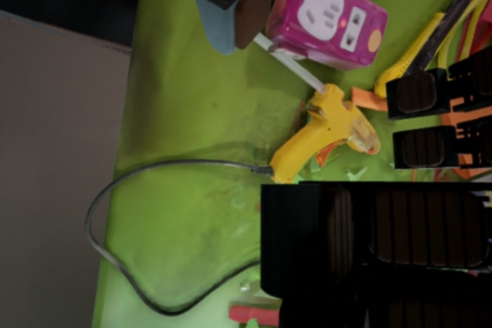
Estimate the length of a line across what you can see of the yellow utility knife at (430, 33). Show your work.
Real span ~ 3.0 cm
Edge pixels: (423, 27), (442, 44)
Span in the image = sqrt((442 - 423)**2 + (44 - 27)**2) = 25 px
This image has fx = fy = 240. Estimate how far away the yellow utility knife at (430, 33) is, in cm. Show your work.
Depth = focal length * real span / span in the image = 240 * 3.0 / 25 = 28.8 cm
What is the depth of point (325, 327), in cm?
4.0
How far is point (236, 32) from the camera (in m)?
0.081
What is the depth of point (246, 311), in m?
0.294
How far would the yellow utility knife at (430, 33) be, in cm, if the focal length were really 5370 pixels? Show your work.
Depth = focal length * real span / span in the image = 5370 * 3.0 / 25 = 644.4 cm
